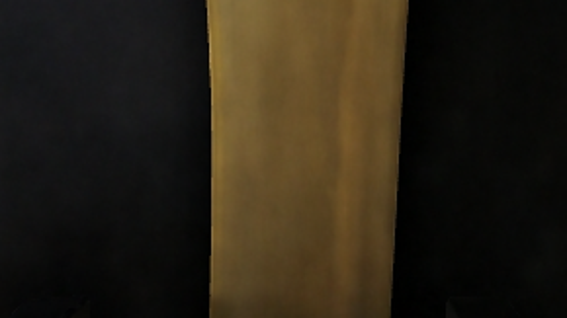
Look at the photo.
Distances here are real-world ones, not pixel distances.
- the point at <395, 293> → the point at <157, 211> length: 31 mm
- sensor-to-point at <108, 256> distance: 127 mm
- range to the point at <395, 299>: 126 mm
- the point at <415, 133> depth from viewpoint: 124 mm
- viewer distance to the point at <157, 211>: 126 mm
- the point at <161, 258> observed depth: 127 mm
- d(the point at <233, 223>, the point at <108, 256>): 21 mm
